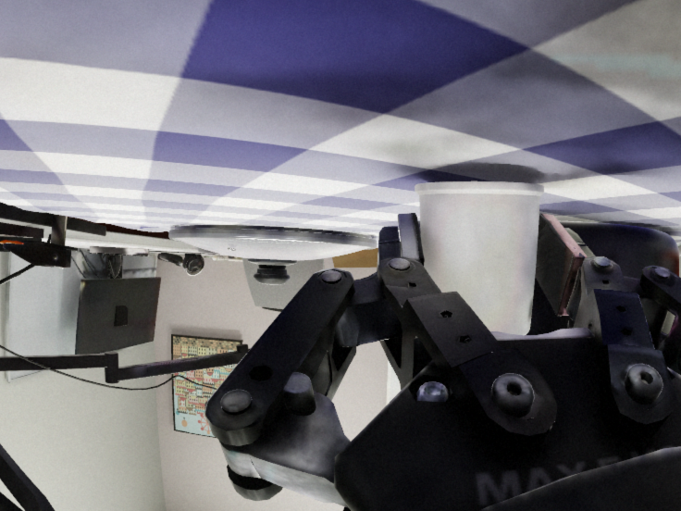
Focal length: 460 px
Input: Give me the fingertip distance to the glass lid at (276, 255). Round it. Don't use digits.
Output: Thirty-four centimetres.
